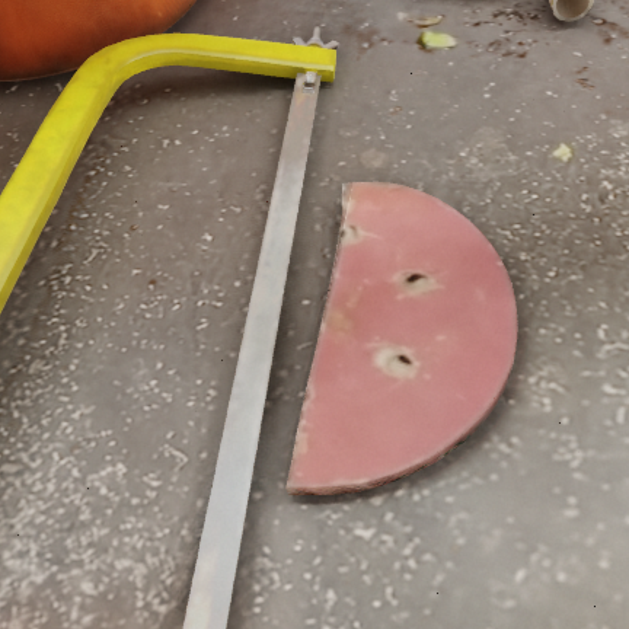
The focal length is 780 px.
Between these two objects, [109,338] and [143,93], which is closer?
[109,338]

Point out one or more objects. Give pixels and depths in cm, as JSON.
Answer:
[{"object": "short pale tube", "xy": [565, 2], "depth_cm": 42.9}, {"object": "pink half disc", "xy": [420, 300], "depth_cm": 29.5}, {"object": "yellow hacksaw", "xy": [312, 61], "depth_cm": 40.3}]

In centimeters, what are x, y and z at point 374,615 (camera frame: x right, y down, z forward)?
(1.8, 8.9, 22.8)

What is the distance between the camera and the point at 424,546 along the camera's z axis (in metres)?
0.240

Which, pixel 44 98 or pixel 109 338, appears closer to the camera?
pixel 109 338

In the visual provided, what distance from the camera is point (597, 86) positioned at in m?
0.381

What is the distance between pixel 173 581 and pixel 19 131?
0.269 m

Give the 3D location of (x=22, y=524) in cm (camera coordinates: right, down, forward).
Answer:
(-9.7, 7.0, 26.2)

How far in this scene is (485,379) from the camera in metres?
0.270

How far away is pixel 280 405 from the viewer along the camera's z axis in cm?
28.0

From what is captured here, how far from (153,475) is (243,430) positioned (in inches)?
1.38

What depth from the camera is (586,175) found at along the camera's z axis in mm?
340

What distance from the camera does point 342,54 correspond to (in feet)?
1.394

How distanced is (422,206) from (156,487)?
0.157 m

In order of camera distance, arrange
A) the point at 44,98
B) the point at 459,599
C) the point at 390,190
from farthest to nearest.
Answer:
1. the point at 44,98
2. the point at 390,190
3. the point at 459,599

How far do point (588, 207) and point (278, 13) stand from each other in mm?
234

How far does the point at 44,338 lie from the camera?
0.314 metres

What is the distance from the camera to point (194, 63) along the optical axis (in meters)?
0.405
